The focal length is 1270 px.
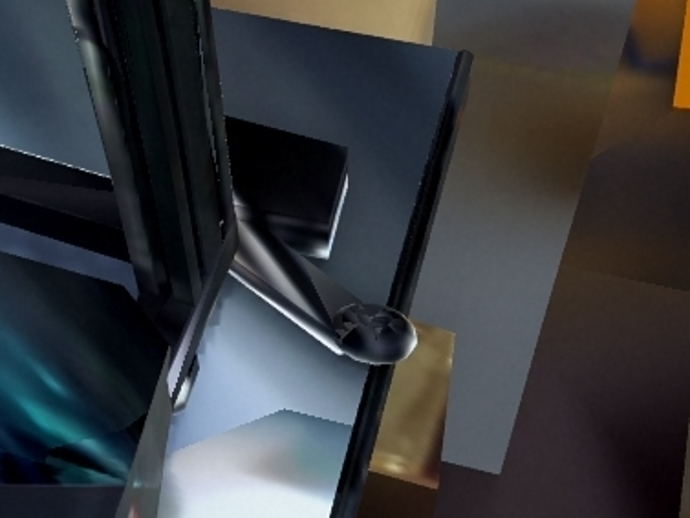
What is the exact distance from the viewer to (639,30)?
1.647m

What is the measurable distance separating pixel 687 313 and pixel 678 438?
0.498ft

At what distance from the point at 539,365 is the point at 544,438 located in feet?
0.280

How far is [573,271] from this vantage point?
1.441 m

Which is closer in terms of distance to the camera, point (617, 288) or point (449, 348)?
point (449, 348)

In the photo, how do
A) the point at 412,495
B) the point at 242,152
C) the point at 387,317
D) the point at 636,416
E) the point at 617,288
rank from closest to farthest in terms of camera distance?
the point at 387,317 → the point at 242,152 → the point at 412,495 → the point at 636,416 → the point at 617,288

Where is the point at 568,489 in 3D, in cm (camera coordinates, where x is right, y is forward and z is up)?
(22.1, 129.5, -23.0)

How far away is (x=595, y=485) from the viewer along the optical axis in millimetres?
1298

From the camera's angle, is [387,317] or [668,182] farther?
[668,182]

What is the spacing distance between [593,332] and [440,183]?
37.20 inches

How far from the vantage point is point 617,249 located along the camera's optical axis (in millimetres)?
1458

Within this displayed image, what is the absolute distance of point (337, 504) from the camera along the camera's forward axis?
1.329 ft

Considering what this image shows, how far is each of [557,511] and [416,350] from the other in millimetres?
395

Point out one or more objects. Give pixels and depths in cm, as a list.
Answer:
- black rectangular block [275,185]: 44.6 cm

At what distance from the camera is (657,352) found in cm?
138.5

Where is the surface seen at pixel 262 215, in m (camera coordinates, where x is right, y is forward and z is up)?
(-0.029, 0.443, 0.015)

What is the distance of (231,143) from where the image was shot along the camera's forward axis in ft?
1.496

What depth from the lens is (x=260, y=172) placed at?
0.449 m
